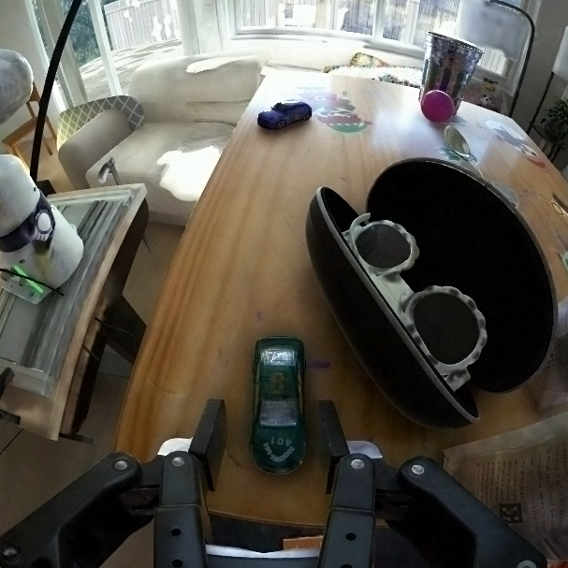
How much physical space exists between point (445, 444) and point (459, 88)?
1.506 ft

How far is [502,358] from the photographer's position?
14.2 centimetres

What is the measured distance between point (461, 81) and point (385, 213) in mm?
322

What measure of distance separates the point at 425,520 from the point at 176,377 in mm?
139

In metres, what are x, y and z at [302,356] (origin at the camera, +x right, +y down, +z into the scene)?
(0.010, 0.037, 0.150)

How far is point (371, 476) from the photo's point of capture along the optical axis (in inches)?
2.86

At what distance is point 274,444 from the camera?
0.124m

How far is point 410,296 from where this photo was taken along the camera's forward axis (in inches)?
5.80

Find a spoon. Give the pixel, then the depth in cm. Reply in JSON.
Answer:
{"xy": [456, 142], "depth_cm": 30.5}

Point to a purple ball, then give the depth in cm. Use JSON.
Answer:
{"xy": [436, 101], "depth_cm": 30.9}

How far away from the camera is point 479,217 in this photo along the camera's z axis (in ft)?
0.520

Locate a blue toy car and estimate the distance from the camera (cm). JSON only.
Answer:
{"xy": [295, 113], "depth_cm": 30.2}

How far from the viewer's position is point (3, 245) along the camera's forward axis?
0.320 metres

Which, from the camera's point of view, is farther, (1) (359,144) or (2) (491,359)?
(1) (359,144)

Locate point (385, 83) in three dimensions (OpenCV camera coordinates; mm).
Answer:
(184, -360, 434)

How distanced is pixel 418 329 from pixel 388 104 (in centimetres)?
38.2

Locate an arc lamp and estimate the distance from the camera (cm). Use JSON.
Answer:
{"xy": [506, 41], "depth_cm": 76.1}

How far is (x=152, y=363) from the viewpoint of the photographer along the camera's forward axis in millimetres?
158

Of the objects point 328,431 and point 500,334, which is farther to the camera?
point 500,334

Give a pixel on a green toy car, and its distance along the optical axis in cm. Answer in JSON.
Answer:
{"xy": [283, 411], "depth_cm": 12.9}

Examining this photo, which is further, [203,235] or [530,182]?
[530,182]

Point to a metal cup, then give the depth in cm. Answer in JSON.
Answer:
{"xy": [454, 64], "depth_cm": 29.3}

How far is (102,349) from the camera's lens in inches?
20.51
